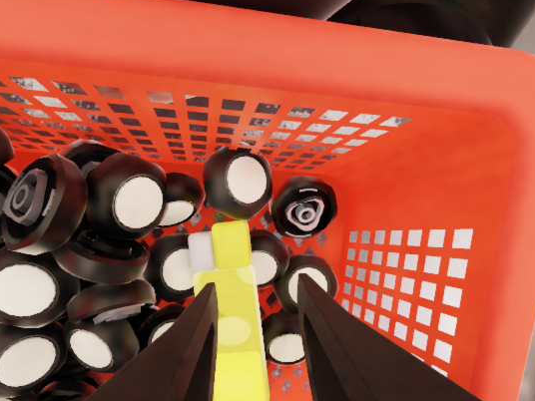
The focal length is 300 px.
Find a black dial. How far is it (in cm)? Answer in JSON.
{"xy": [33, 197], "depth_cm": 8.4}
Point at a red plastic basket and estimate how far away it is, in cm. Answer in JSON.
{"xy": [518, 153], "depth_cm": 7.7}
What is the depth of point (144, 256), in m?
0.106
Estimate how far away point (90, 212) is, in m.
0.095
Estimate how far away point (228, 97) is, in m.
0.073
